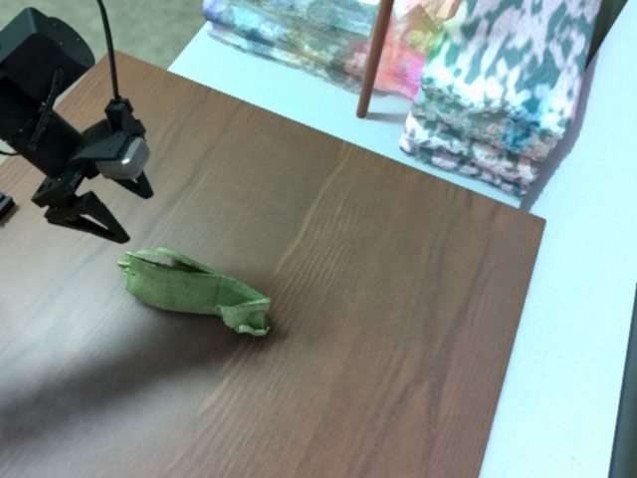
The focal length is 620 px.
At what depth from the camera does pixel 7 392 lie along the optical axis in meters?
0.77

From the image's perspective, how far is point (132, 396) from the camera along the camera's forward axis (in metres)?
0.78

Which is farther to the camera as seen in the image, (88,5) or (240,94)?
(88,5)

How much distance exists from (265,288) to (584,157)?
20.01 inches

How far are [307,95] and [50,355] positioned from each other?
0.72 metres

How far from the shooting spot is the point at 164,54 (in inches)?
84.58

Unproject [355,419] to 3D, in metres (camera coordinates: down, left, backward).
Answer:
(0.230, -0.047, -0.792)

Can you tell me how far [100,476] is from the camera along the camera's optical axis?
72.5 cm

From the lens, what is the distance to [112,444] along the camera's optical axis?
0.74 meters

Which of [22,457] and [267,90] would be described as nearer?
[22,457]

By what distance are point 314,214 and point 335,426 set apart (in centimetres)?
32.3

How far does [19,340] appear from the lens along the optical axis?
0.80m

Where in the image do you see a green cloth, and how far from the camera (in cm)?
(221, 293), 81.5 cm

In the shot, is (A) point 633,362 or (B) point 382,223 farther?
(B) point 382,223

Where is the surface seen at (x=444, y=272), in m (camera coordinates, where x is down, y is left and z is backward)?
(0.049, -0.187, -0.924)

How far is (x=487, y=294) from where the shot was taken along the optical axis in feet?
2.99

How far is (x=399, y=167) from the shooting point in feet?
3.35

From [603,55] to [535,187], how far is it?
0.27 metres
